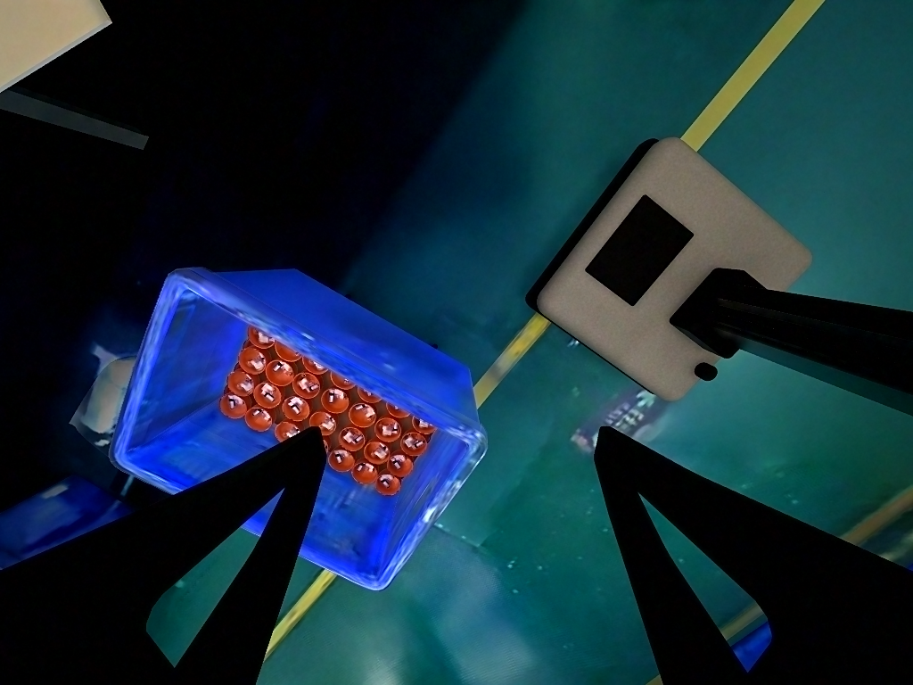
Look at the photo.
To land the fingertips on pixel (57,21), translate the gripper 260 mm left, 167 mm up and 195 mm forward.
